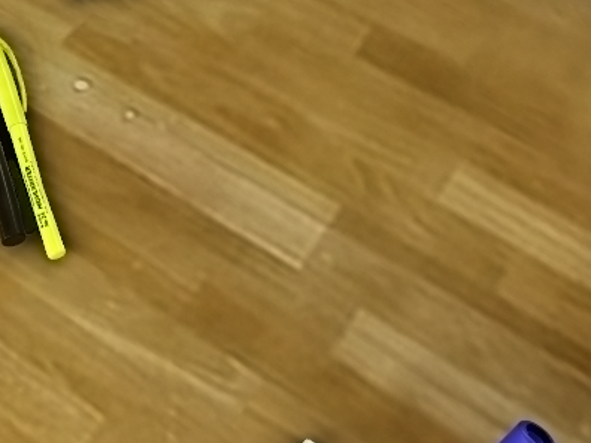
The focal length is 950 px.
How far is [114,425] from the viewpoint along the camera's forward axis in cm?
43.0

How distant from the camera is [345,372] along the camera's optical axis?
1.469 feet

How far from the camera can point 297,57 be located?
20.11 inches

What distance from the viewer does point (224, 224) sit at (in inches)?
18.53

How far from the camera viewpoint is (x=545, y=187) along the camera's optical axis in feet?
1.613

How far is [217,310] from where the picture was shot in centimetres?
45.4

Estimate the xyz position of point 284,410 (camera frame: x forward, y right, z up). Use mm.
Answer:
(439, -6, -85)

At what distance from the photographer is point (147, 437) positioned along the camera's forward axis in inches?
16.89

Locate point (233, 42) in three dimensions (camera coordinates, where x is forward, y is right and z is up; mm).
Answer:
(512, -34, 97)

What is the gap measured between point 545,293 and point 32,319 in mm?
242

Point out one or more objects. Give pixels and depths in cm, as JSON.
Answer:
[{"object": "black pen", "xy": [17, 221], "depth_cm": 45.0}]

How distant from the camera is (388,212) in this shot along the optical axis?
1.574ft
